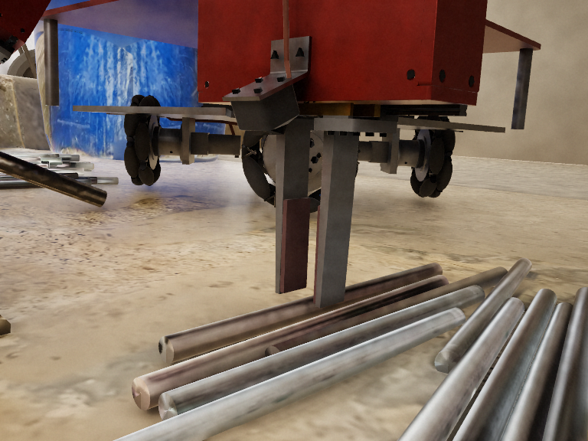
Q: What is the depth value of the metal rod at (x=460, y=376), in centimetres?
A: About 21.7 cm
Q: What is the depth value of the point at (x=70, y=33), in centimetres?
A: About 140.6 cm
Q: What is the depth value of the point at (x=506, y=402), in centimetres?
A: About 19.6 cm
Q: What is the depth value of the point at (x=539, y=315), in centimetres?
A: About 29.3 cm
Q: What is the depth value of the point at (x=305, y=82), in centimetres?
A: About 27.4 cm
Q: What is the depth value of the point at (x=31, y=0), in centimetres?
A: About 59.8 cm
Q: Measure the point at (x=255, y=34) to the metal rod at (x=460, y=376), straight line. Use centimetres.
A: About 20.0 cm
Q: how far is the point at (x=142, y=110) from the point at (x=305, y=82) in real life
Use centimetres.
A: About 43.9 cm
